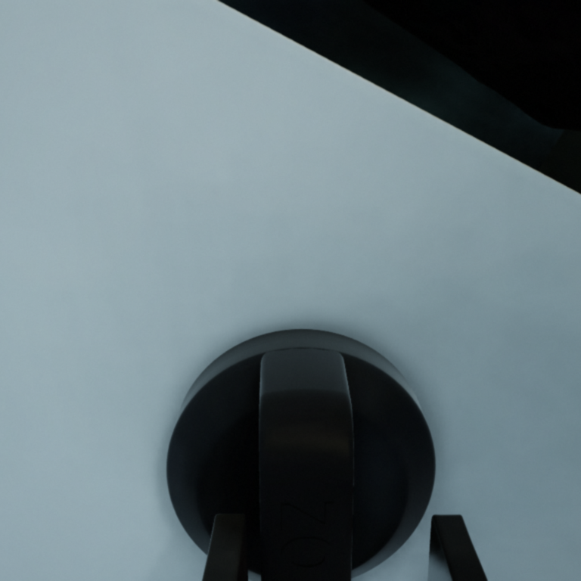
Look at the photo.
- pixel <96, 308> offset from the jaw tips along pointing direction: 0.04 m
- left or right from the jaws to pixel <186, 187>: left
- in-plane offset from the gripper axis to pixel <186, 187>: left: 0.04 m / up: 0.08 m
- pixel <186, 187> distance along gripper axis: 0.04 m
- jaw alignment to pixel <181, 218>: left: 0.04 m / up: 0.08 m
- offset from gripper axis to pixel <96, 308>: left: 0.07 m / up: 0.05 m
